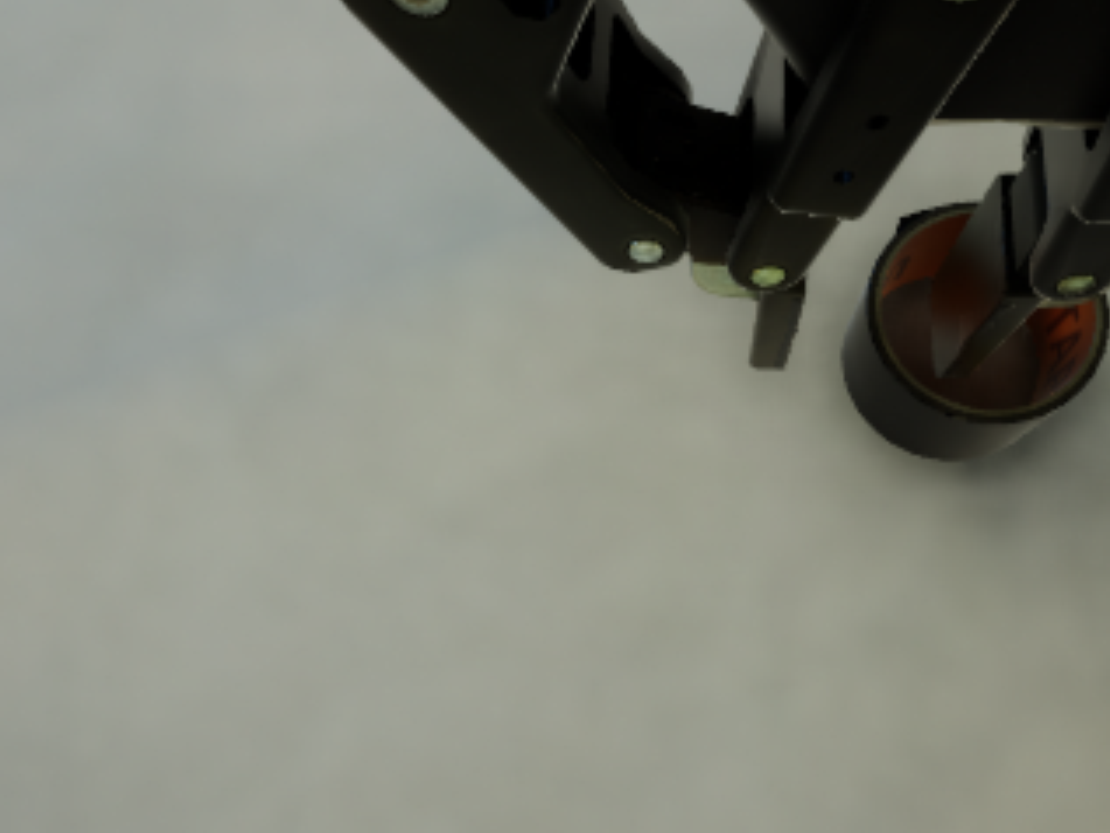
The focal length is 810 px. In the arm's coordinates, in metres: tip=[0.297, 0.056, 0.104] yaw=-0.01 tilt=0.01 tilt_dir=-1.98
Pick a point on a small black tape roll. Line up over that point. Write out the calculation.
Small black tape roll: at (866, 379)
Where the gripper would land: (837, 372)
Gap right in the image ≈ 0.003 m
Gap up in the image ≈ -0.007 m
Image right, in the arm's axes = (cos(yaw), sin(yaw)) = (cos(-0.01), sin(-0.01)) = (1.000, -0.010)
Image up, in the arm's axes = (-sin(yaw), cos(yaw)) = (0.010, 1.000)
Move = gap right * image right + gap up * image up = 0.003 * (1.000, -0.010) + (-0.007) * (0.010, 1.000) = (0.003, -0.007) m
Goal = tip + move = (0.297, 0.056) + (0.003, -0.007) = (0.300, 0.049) m
Distance to move = sqrt(0.003^2 + (-0.007)^2) = 0.008 m
Already lined up (within 0.02 m)? 0.008 < 0.02, so yes
